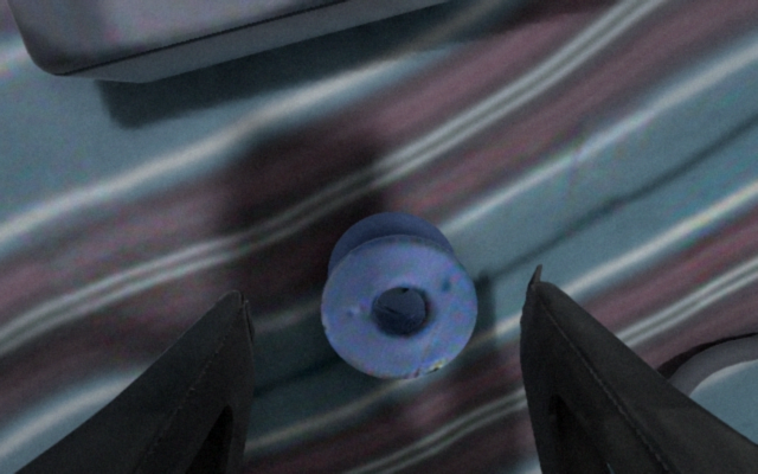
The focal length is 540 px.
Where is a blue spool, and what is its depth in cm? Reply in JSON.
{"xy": [442, 281], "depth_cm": 10.2}
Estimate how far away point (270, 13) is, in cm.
7.7
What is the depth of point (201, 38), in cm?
7.8
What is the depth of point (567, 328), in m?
0.077
